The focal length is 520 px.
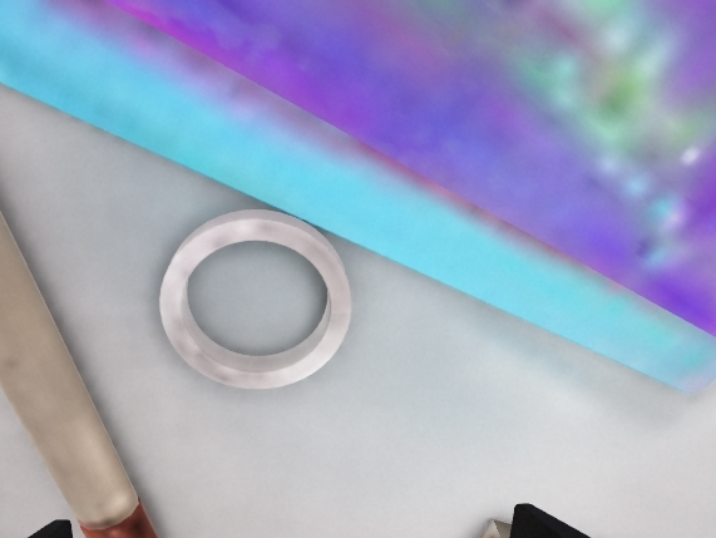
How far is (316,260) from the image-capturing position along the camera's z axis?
0.164 m

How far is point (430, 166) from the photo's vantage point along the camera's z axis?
157mm

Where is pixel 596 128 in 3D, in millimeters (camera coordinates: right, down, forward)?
(67, -40, 157)

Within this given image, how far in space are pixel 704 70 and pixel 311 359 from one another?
0.142 meters

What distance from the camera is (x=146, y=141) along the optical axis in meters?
0.150

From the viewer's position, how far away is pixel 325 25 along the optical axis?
5.39 inches

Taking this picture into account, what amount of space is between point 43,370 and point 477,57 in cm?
16.2

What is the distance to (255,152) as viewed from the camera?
0.511 ft

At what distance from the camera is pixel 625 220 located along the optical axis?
171 millimetres

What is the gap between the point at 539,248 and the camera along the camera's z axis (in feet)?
0.600

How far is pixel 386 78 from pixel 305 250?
5.5 centimetres

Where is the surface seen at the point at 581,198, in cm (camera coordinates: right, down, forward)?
(6.7, -2.1, 16.6)

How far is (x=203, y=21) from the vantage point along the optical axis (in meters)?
0.133

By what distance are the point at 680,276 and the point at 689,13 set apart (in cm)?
8.1

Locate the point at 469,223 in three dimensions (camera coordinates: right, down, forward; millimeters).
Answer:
(35, -15, 176)

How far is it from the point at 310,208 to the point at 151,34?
0.220ft

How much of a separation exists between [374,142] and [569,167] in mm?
59

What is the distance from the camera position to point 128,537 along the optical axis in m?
0.192
